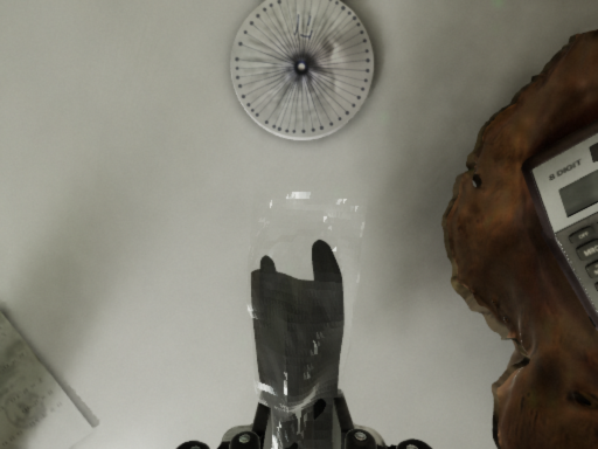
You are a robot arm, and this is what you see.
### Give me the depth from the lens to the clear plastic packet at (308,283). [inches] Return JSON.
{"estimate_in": 4.7}

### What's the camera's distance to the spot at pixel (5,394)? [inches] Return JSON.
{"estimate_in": 8.6}

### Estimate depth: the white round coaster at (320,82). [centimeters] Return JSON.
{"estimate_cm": 19.5}

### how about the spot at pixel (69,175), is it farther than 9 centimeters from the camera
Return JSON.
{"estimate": true}

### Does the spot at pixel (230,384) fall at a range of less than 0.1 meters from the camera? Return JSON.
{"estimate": false}

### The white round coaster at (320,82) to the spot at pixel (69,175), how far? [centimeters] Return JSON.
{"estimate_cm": 20.3}

